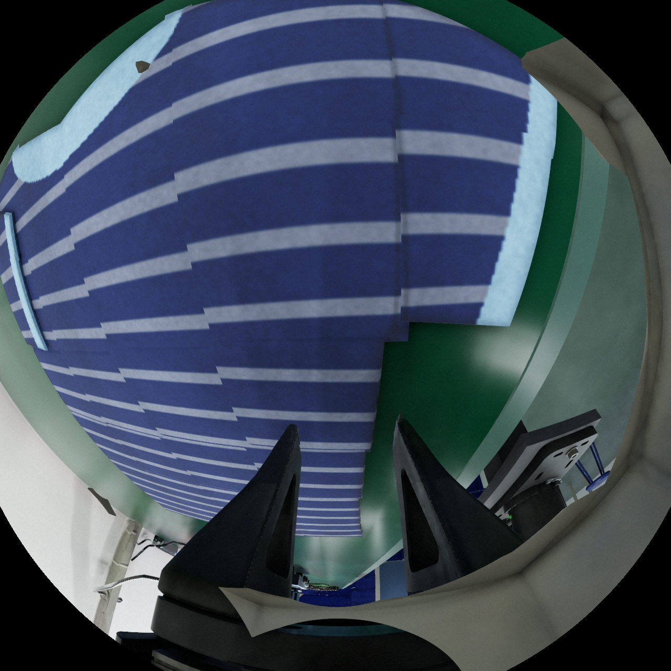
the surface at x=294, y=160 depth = 6.4 cm
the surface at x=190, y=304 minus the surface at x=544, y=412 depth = -117.0 cm
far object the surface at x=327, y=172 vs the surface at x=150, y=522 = the surface at x=150, y=522
